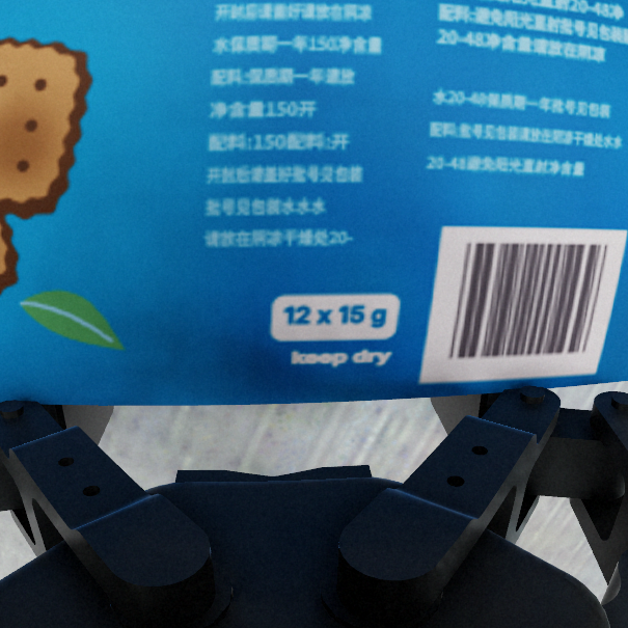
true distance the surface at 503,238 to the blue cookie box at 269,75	5.0 centimetres
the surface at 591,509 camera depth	10.4 centimetres
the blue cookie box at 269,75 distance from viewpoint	9.0 centimetres
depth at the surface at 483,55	9.1 centimetres
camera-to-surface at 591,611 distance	6.0 centimetres
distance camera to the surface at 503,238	10.2 centimetres
